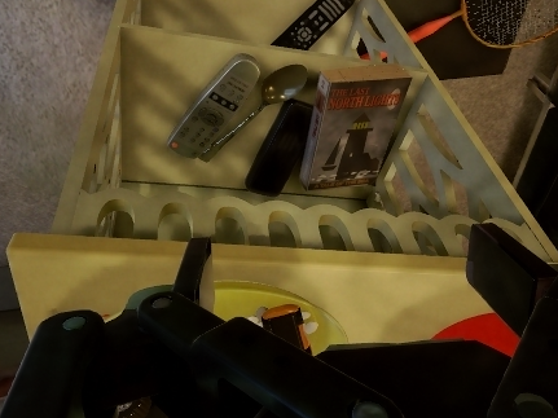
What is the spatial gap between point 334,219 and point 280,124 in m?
0.265

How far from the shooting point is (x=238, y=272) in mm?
295

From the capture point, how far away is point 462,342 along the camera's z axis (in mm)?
99

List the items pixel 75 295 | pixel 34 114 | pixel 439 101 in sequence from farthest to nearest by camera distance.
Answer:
pixel 34 114, pixel 439 101, pixel 75 295

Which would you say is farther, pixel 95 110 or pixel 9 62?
pixel 9 62

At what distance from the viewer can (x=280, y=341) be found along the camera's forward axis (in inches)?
3.52

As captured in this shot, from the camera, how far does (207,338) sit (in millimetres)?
91

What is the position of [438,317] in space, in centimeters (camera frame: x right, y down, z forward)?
(12.0, 8.2, 36.2)

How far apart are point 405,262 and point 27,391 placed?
0.268 metres

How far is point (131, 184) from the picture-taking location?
26.36 inches

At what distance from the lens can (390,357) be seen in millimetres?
95

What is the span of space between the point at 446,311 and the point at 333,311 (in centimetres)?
8.8

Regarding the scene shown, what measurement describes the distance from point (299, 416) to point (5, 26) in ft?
4.858

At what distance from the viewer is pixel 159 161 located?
651mm

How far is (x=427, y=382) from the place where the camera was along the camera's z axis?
0.289 feet

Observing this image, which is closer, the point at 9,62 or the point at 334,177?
the point at 334,177

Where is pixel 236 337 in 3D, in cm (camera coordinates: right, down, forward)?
(-0.8, 2.4, 9.1)
